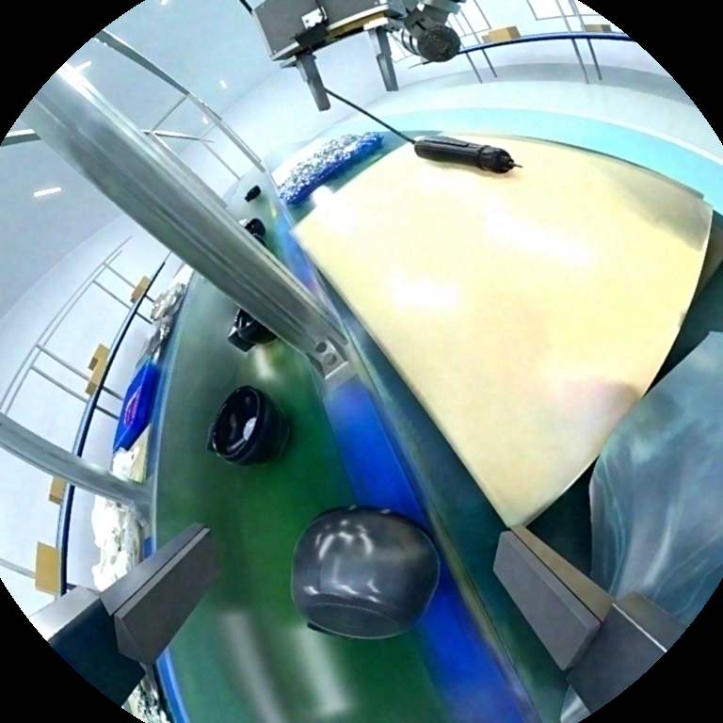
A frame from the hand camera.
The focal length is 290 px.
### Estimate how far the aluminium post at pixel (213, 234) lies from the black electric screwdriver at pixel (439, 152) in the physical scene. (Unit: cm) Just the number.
31.6

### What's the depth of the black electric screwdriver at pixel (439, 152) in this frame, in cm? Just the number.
31.0

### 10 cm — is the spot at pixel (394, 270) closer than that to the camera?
no

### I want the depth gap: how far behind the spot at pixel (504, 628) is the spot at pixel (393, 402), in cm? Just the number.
12.4

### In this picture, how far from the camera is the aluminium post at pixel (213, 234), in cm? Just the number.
17.1

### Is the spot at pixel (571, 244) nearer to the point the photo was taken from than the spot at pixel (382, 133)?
yes

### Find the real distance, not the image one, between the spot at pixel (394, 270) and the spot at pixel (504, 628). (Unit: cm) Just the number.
28.7

